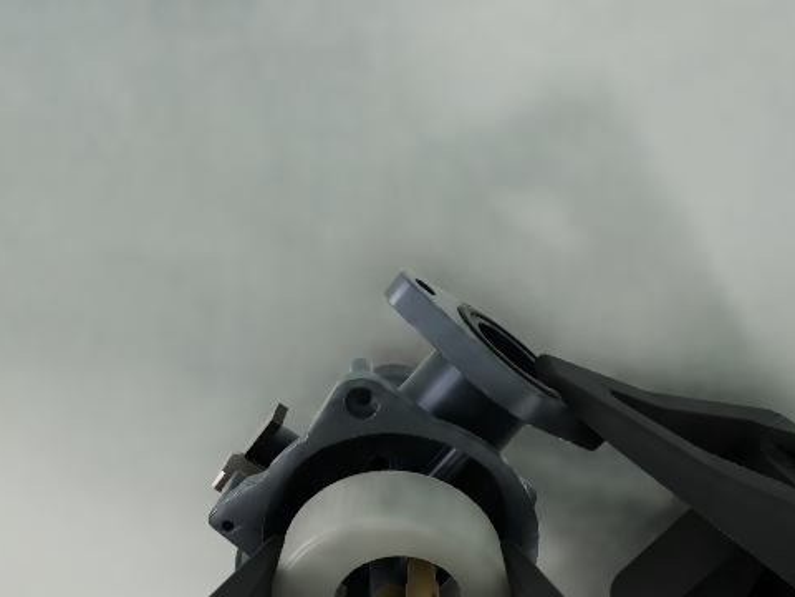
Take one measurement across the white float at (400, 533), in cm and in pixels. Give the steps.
Real size ≈ 3.6 cm
Endpoints: (286, 533), (496, 533)
Size in the image = 496 - 286 = 210 px
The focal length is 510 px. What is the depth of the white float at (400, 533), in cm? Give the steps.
Distance from the camera = focal length * real size / size in the image = 510 * 3.6 / 210 = 8.7 cm
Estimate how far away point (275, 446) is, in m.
0.12
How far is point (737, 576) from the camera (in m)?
0.13
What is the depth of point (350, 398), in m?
0.09
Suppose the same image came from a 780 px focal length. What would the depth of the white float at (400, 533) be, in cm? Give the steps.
Distance from the camera = focal length * real size / size in the image = 780 * 3.6 / 210 = 13.4 cm
